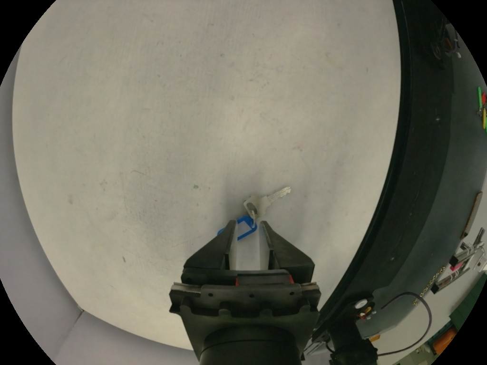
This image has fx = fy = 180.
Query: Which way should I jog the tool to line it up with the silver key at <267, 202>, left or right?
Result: right
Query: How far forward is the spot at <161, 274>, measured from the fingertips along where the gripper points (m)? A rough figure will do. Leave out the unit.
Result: 0.04
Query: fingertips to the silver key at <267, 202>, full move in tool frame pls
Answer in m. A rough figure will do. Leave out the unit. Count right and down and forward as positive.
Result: [0.02, -0.03, 0.01]
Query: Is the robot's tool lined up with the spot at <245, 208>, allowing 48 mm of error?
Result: Yes
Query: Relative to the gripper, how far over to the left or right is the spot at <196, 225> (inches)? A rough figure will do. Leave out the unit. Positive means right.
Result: -2
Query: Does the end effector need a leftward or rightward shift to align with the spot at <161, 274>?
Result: left
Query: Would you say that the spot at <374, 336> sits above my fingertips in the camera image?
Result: No
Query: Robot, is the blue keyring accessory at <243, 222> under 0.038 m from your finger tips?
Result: Yes
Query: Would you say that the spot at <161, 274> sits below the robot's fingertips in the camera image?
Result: Yes
